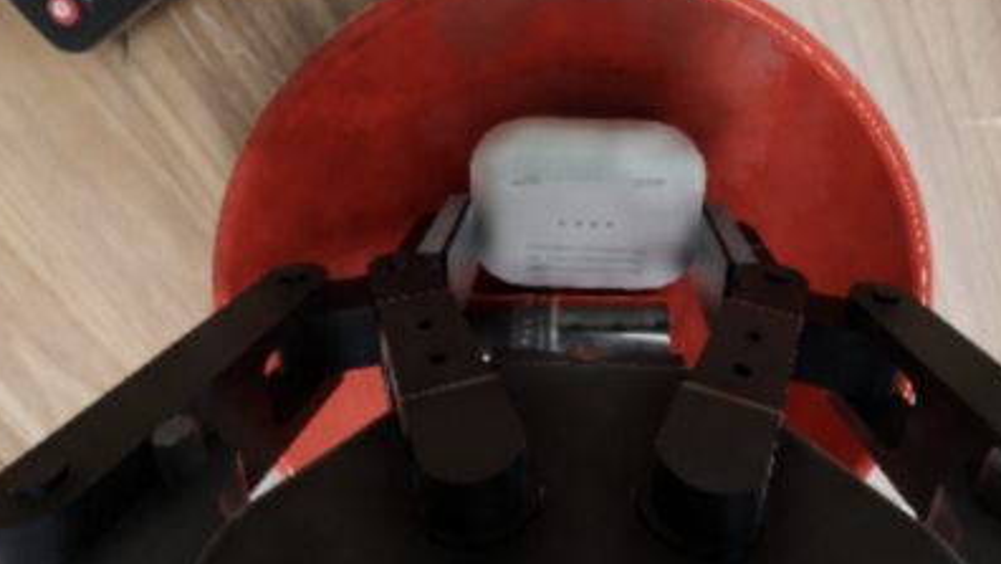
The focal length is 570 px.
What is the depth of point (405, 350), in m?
0.081
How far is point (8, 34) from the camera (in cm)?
17.1
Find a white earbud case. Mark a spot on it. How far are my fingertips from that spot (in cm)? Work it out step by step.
Where the fingertips would meet: at (585, 235), depth ≈ 15.7 cm
White earbud case: at (564, 211), depth ≈ 14.2 cm
Ahead = object depth - fingertip depth = 14.2 - 15.7 = -1.5 cm
Right of the fingertips ≈ -0.5 cm
Down from the fingertips ≈ -0.7 cm
Distance = √(ahead² + right² + down²) = √((-1.5)² + (-0.5)² + (-0.7)²) = 1.7 cm
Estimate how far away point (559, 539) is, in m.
0.061
